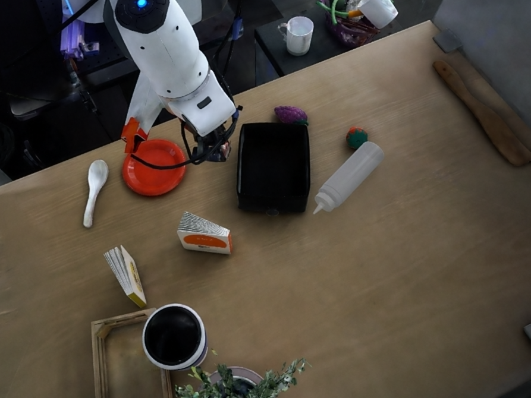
> Would you mind estimating how wide the black box at [267, 153] is? Answer in centimeters. No need to be exact. Return JSON.
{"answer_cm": 14}
> Looking at this photo, is the green plant or the white soup spoon farther from where the picture was taken? Return JSON.
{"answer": "white soup spoon"}
> Give me the range from the camera to the wooden spatula. Answer in centimeters. No need to be exact. Return JSON.
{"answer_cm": 94}
